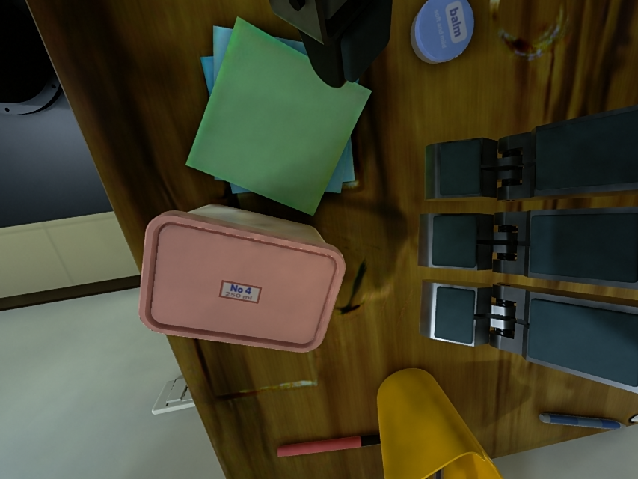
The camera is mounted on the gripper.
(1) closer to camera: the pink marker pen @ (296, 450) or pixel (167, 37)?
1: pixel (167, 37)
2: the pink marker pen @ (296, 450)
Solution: 1
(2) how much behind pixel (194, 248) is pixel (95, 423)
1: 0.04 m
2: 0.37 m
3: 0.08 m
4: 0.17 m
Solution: 2
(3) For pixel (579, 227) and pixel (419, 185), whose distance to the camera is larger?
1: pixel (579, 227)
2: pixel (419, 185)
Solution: 2
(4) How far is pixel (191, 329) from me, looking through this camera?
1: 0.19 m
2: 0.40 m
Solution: 1
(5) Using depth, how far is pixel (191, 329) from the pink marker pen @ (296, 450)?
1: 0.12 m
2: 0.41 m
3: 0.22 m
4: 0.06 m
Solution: 3
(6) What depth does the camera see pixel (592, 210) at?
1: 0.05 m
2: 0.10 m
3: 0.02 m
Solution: 2
